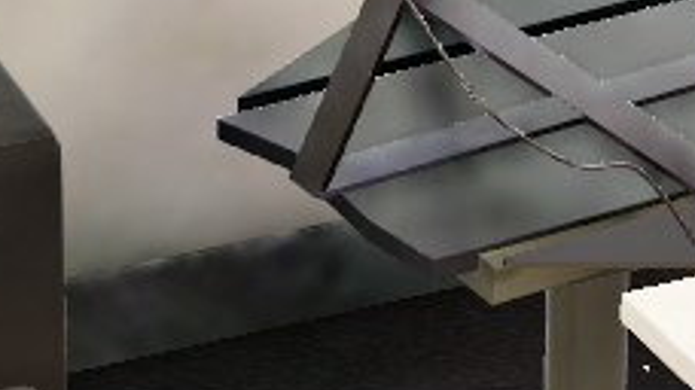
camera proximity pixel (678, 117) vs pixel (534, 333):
pixel (678, 117)
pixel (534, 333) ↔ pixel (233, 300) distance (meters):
0.34
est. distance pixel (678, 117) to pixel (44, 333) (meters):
0.65
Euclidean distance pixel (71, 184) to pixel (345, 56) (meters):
0.95
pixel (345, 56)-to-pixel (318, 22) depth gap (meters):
0.93
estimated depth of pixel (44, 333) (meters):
4.57
